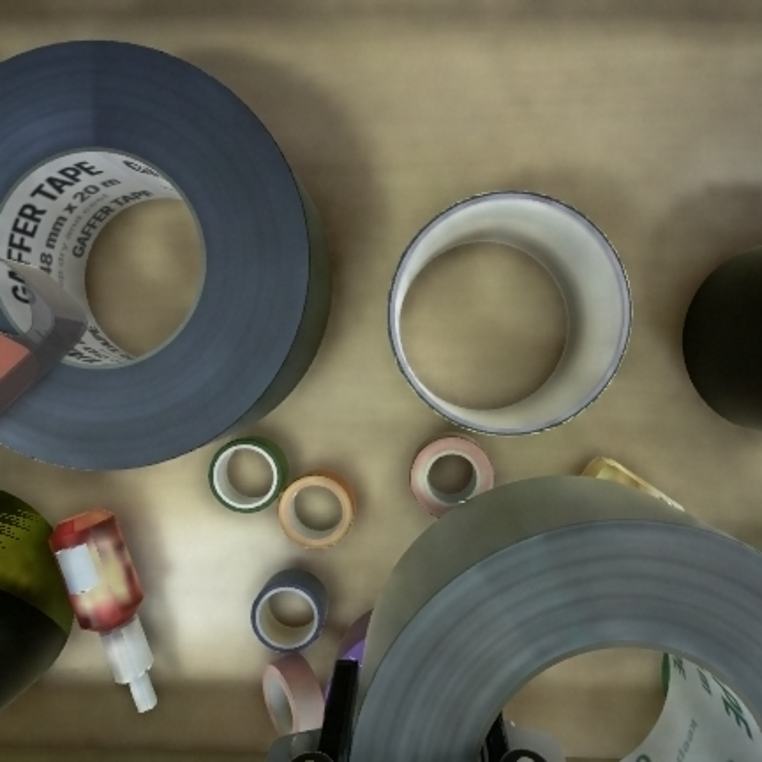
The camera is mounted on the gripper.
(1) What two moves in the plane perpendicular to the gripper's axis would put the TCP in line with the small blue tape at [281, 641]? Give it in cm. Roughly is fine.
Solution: In gripper coordinates, pointing the fingers straight at the small blue tape at [281, 641] calls for a shift of 6 cm to the left and 2 cm down.
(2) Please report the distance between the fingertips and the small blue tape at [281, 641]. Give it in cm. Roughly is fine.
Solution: Around 9 cm to the small blue tape at [281, 641].
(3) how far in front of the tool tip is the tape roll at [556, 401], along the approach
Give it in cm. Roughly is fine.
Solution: Roughly 4 cm ahead of the tips.
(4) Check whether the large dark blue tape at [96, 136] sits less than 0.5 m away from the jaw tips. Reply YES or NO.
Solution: YES
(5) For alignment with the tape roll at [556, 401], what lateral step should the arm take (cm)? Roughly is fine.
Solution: 6 cm to the right, approximately.
